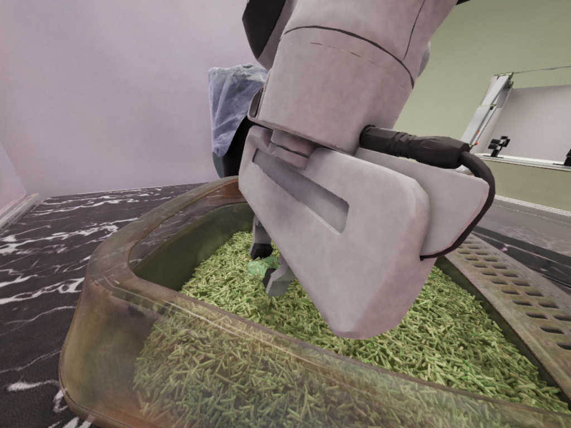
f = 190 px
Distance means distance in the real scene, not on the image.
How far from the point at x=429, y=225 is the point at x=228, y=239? 269 millimeters
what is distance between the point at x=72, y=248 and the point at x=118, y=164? 360 millimeters
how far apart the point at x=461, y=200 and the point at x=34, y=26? 755 millimeters
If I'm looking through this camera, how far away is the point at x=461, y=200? 63 millimeters
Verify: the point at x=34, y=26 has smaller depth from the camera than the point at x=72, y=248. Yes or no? no
